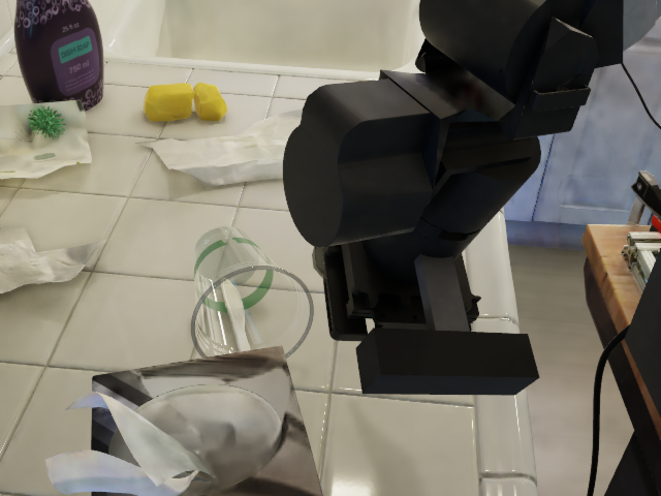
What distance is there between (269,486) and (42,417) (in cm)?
25.8

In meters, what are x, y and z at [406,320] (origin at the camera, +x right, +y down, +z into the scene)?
(0.043, 0.041, 0.445)

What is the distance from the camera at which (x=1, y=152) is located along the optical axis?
2.730ft

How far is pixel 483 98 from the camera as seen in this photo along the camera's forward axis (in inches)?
14.40

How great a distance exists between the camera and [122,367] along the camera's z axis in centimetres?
61.4

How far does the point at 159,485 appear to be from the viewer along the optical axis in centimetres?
34.3

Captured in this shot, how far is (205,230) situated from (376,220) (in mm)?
417

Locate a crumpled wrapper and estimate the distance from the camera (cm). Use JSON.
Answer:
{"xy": [17, 162], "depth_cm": 82.0}

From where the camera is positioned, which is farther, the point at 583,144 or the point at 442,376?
the point at 583,144

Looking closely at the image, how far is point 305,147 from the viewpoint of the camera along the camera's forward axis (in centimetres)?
35.7

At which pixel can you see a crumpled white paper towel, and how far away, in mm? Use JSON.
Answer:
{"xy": [55, 264], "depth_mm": 693}

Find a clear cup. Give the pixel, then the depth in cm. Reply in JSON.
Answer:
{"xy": [228, 253], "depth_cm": 61.0}

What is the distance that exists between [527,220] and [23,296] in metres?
1.647

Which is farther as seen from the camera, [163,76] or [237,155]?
[163,76]

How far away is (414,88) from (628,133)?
1.709 metres

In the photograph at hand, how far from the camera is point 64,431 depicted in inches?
22.26

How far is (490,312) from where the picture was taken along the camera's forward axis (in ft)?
2.211

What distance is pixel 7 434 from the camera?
1.844 ft

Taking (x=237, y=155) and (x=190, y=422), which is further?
(x=237, y=155)

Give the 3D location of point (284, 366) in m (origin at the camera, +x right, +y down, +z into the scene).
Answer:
(-0.026, 0.068, 0.449)
